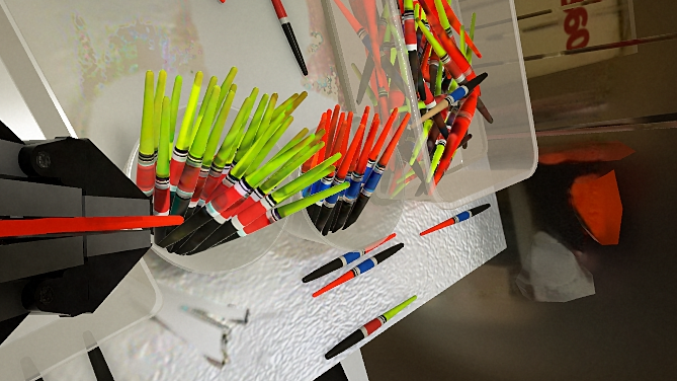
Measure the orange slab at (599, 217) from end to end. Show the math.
Actual size ≈ 9.7 cm
Endpoints: (591, 181), (606, 245)
Size in pixels = √((606 - 591)² + (245 - 181)²) = 66 px
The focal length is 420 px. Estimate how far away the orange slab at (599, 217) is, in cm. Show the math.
Distance from the camera = focal length · actual size / size in pixels = 420 · 9.7 / 66 = 61.7 cm
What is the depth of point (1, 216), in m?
0.093
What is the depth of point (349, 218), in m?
0.367
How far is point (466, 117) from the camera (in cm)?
40.0
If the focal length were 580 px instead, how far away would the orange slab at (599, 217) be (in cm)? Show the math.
Distance from the camera = focal length · actual size / size in pixels = 580 · 9.7 / 66 = 85.2 cm
